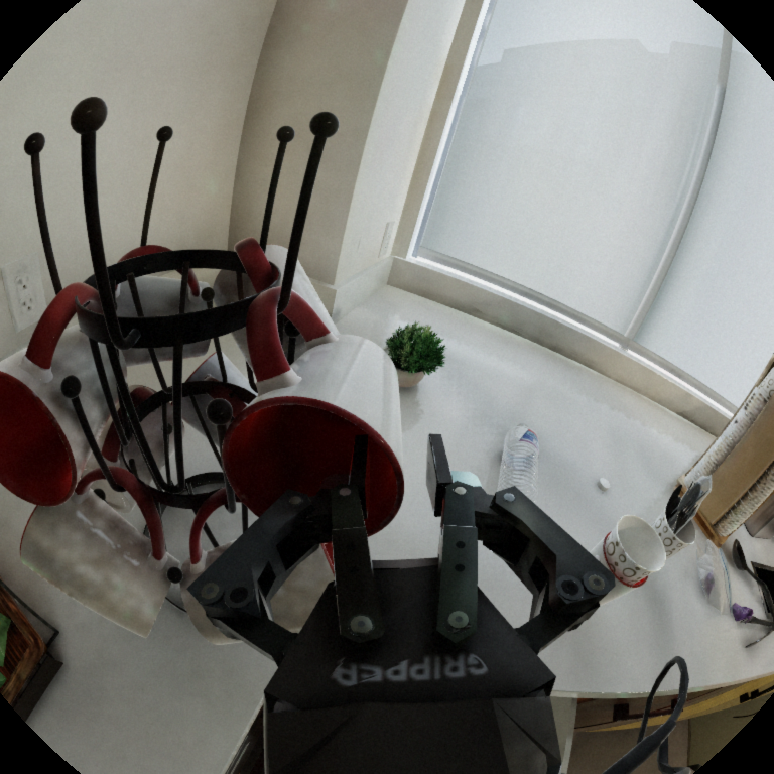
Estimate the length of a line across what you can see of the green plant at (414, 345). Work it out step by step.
Actual size: about 10.7 cm
Endpoints: (405, 325), (426, 373)
Size in pixels = sqrt((426 - 405)^2 + (373 - 325)^2) = 52 px
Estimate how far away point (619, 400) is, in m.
0.94
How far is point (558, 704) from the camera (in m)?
0.31
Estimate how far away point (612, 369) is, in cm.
104.5
